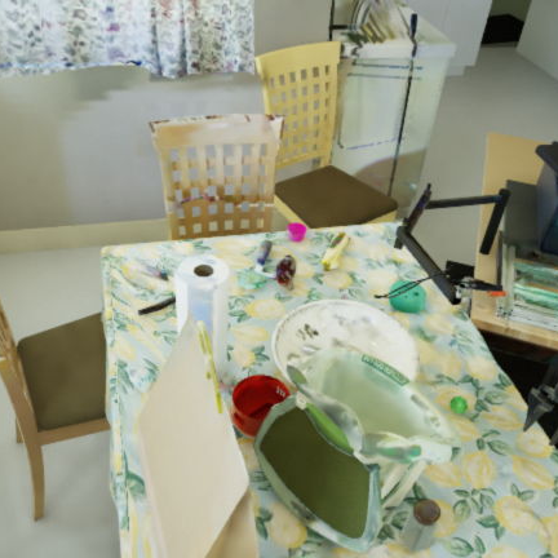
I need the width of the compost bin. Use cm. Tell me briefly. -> Something like 32.6 cm.
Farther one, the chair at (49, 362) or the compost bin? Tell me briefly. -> That's the chair.
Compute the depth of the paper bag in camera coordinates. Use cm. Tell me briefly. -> About 100.4 cm from the camera.
